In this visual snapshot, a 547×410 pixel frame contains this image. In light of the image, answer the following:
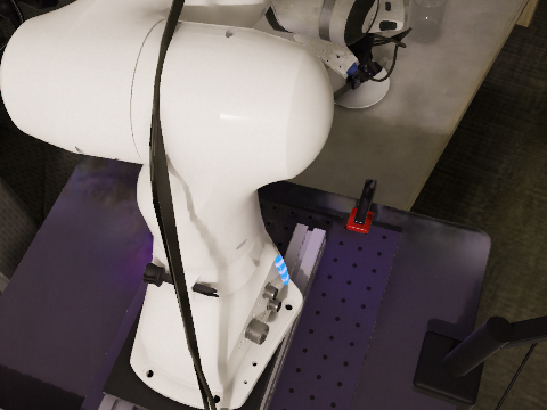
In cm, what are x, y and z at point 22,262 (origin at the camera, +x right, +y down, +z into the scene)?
(-35.0, 8.0, 87.2)

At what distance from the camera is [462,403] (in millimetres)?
720

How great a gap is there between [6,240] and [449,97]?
3.053 feet

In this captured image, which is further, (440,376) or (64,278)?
(64,278)

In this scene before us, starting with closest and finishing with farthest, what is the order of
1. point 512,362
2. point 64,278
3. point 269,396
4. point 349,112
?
point 269,396, point 64,278, point 349,112, point 512,362

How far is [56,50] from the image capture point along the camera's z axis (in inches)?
17.28

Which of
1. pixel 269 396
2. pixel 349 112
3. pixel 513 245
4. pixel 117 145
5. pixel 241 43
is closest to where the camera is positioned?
pixel 241 43

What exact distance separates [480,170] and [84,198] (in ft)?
3.872

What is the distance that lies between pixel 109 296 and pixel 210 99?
0.494 meters

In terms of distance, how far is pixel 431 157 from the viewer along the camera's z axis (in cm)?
126.4

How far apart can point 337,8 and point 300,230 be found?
416mm

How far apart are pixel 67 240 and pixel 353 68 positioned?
58.3 centimetres

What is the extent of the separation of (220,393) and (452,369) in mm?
258

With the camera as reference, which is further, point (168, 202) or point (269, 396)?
point (269, 396)

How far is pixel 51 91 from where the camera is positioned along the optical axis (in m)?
0.440

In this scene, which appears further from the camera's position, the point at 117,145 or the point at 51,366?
the point at 51,366

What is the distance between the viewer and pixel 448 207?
67.08 inches

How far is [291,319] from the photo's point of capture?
72.2 centimetres

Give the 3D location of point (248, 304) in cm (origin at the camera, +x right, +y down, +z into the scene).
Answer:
(-2.5, 10.3, 65.7)

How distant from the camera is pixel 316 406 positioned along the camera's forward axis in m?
0.732

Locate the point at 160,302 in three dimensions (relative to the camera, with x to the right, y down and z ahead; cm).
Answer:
(-11.8, 10.1, 65.7)

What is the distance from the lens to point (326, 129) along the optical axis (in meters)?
0.444

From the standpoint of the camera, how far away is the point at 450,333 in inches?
30.59
